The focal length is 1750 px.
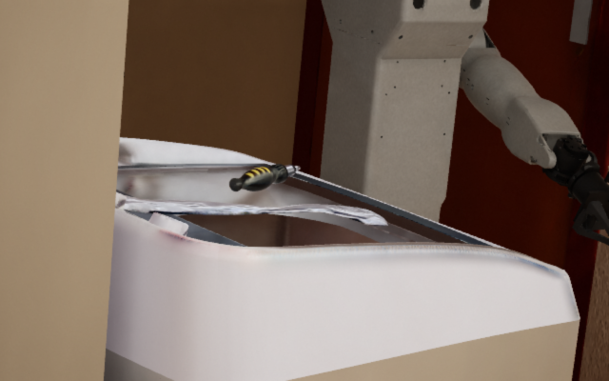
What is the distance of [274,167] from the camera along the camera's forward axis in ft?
8.251

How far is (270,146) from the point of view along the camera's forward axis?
419.9cm

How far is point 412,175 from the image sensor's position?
313.9 centimetres

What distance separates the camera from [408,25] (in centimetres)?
298.3

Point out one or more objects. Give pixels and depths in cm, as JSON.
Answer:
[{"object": "plastic bag", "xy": [221, 208], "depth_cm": 225.6}]

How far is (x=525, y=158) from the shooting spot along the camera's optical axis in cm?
309.6

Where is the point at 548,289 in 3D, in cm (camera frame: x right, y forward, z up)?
(31.8, 227.7, -12.8)

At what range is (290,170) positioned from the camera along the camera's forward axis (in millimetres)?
2550

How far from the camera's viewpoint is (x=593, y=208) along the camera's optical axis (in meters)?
2.912

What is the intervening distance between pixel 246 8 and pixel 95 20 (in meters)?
2.429

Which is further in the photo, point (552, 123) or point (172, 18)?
point (172, 18)

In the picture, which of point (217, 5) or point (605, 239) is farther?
point (217, 5)

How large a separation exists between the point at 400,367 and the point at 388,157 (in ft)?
3.355

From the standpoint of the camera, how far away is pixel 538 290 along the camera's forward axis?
226.4 cm

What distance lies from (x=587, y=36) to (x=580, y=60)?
1.99 inches

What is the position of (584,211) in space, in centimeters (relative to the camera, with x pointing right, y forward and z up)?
(46.9, 292.7, -3.6)

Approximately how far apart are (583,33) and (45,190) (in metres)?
1.837

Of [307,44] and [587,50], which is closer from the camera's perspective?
[587,50]
